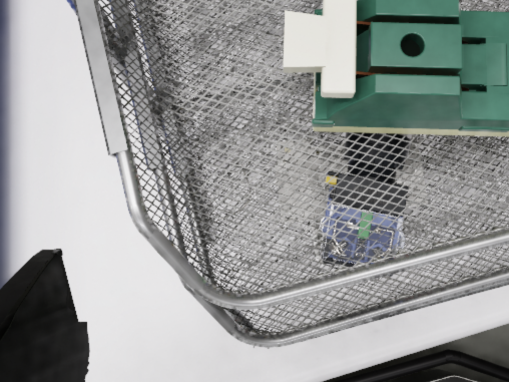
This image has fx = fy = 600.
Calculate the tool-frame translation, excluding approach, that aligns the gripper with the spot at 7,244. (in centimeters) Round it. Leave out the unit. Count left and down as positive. [18, 16]
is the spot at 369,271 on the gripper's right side Yes.
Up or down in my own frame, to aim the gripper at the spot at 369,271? down
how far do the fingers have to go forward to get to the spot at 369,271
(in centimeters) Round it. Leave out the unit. 8
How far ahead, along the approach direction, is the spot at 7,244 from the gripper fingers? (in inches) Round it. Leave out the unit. 8
